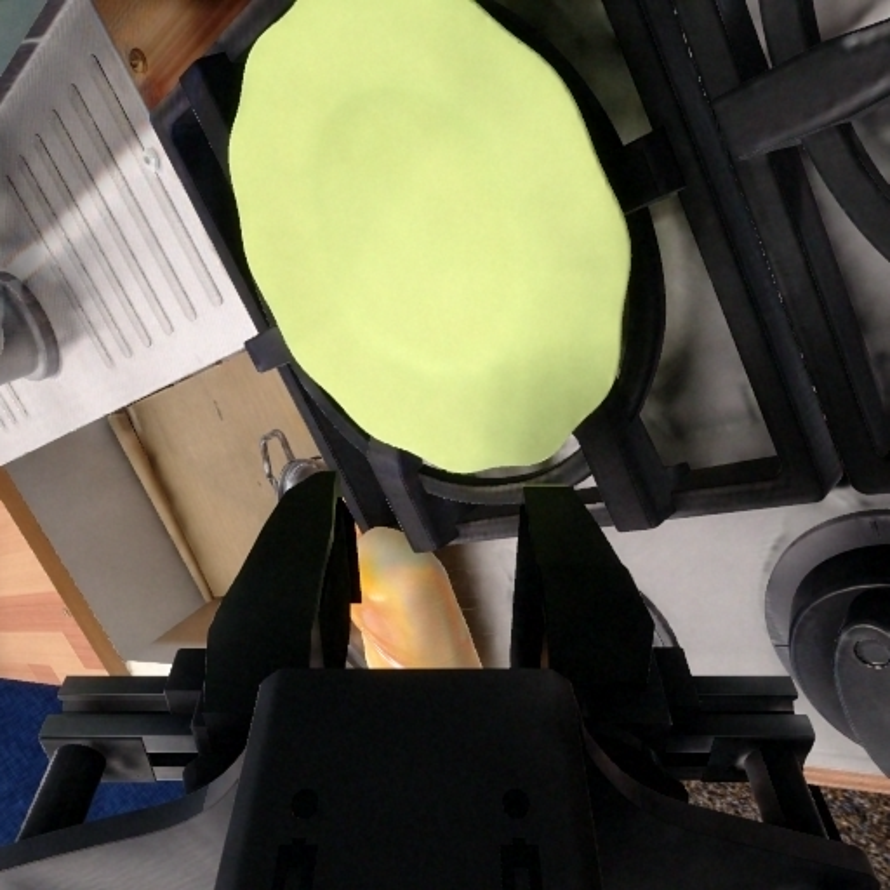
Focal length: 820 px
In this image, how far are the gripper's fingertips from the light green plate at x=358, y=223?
My estimate: 6.9 cm.
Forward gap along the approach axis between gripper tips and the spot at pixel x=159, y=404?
Around 34.5 cm forward.
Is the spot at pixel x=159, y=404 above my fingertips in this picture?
Yes.
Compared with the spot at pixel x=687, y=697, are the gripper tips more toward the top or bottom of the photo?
The gripper tips are nearer the top of the photo than the spot at pixel x=687, y=697.
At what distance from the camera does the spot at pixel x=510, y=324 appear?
Close to 15.7 cm.
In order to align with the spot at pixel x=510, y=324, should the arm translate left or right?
Right, I think.
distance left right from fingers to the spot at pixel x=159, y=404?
18.5 cm to the left, roughly.
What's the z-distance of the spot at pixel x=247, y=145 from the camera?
I'd estimate 17.6 cm.
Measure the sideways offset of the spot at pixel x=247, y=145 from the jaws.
I'd say 4.0 cm to the left.
